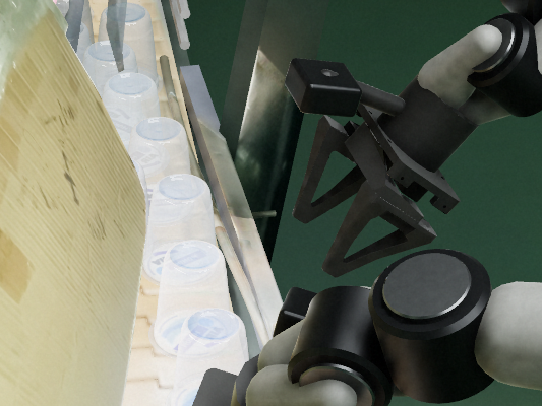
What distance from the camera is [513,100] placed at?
1312mm

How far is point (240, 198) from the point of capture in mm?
1614

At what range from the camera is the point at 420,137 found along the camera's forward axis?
52.81 inches

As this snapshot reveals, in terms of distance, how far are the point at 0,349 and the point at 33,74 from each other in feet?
0.884

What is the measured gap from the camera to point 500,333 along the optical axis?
0.964 m

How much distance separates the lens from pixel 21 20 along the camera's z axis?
131.5 centimetres

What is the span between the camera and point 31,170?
4.042 feet

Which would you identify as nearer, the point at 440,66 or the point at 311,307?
the point at 311,307

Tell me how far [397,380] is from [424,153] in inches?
14.32

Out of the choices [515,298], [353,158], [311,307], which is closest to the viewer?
[515,298]

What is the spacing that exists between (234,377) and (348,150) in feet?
1.018

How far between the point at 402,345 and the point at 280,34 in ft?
2.243

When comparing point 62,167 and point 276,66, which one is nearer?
point 62,167

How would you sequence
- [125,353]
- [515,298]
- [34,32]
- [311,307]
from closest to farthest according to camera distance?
[515,298], [311,307], [125,353], [34,32]

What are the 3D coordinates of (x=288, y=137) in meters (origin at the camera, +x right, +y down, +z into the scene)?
(0.015, -0.057, 1.684)

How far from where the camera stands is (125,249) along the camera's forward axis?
1321 mm

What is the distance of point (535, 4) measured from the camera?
1.301m

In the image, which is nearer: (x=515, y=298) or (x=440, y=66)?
(x=515, y=298)

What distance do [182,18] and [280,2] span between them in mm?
273

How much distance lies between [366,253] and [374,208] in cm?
5.0

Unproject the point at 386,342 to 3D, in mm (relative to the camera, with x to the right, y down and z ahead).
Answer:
(59, 72, 986)

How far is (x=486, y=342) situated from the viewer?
96.9 centimetres

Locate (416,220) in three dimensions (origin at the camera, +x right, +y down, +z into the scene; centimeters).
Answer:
(10.1, 1.2, 134.0)
